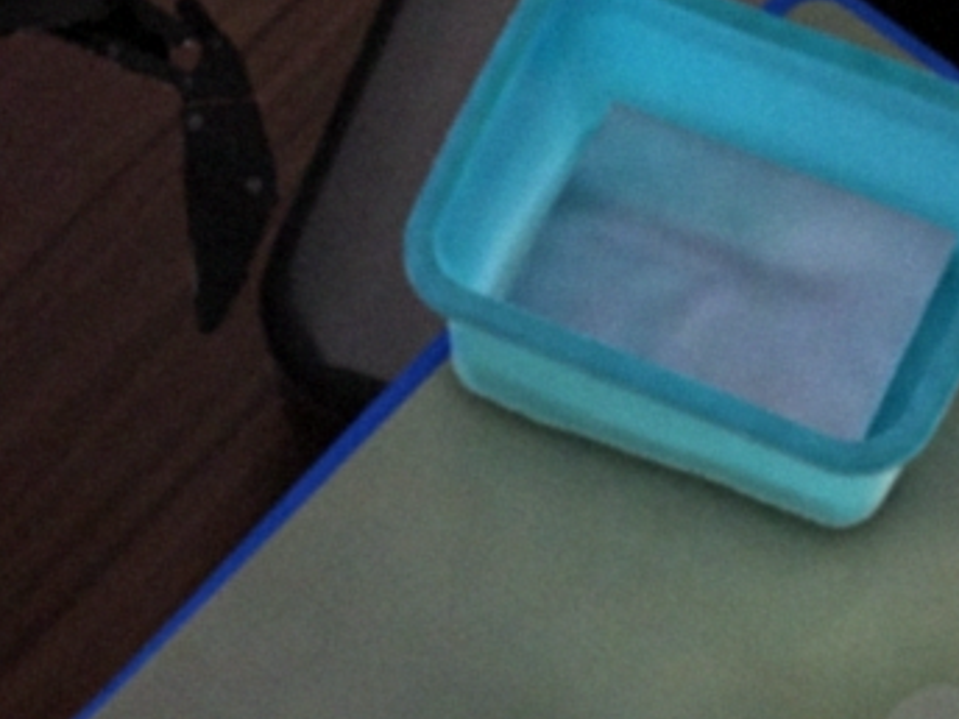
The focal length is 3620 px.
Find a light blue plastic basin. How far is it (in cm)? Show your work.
Position in the image: (597, 26)
Edges: (633, 452), (796, 22)
Size in the image = sqrt((796 - 633)^2 + (452 - 22)^2) = 460 px
Actual size ≈ 16.2 cm
Depth = focal length * actual size / size in the image = 3620 * 16.2 / 460 = 127.5 cm
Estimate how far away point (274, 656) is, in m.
1.317
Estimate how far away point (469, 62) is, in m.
1.840
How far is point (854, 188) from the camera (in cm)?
132.4
